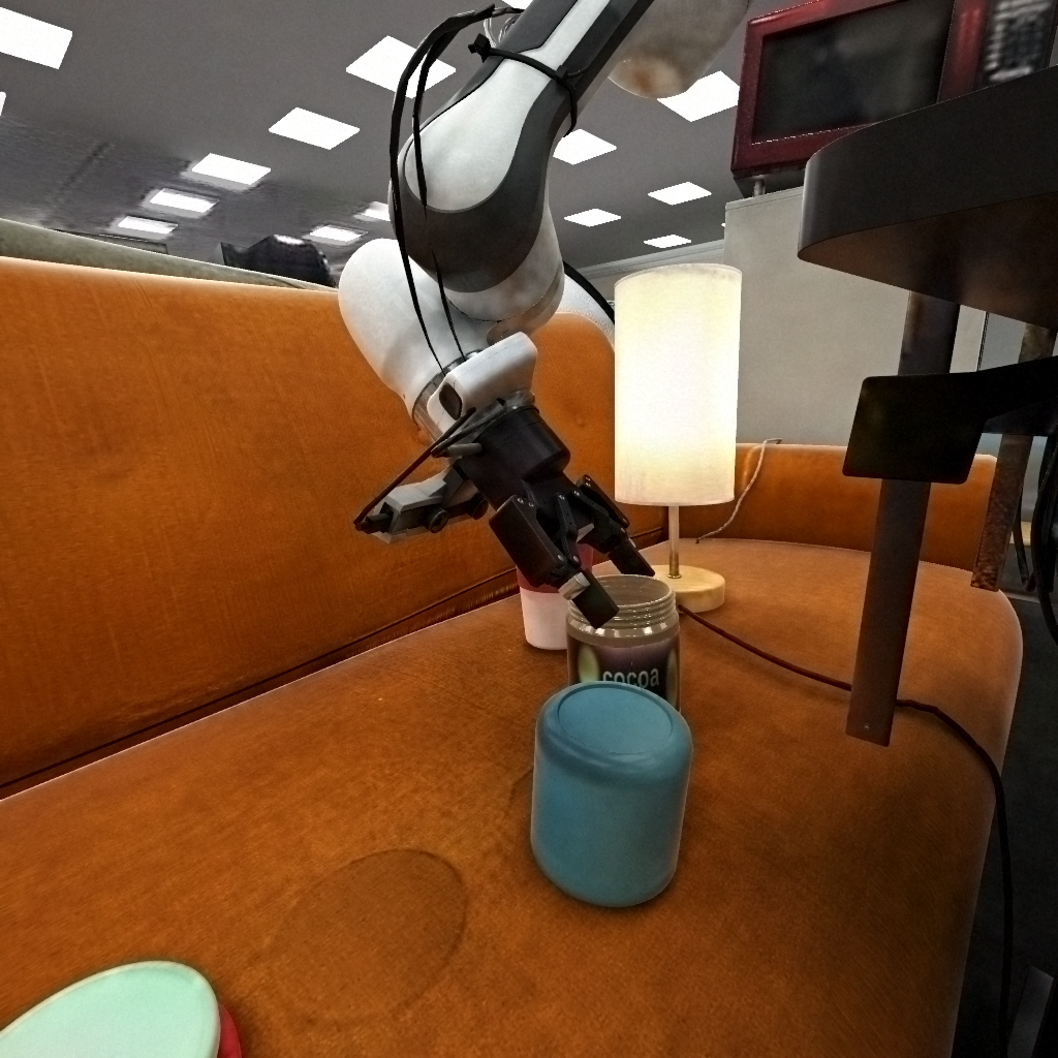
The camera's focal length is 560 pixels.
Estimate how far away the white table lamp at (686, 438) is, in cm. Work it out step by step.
Physical size: about 13.4 cm
Endpoints: (615, 438), (735, 438)
Size in pixels = 735 - 615 = 120 px
Depth = focal length * physical size / size in pixels = 560 * 13.4 / 120 = 62.5 cm
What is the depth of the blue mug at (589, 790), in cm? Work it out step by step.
Physical size: about 7.7 cm
Endpoints: (533, 783), (684, 804)
Size in pixels = sqrt((684 - 533)^2 + (804 - 783)^2) = 152 px
Depth = focal length * physical size / size in pixels = 560 * 7.7 / 152 = 28.4 cm
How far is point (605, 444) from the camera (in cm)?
102.0
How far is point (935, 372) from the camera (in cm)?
23.1
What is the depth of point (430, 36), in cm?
29.4
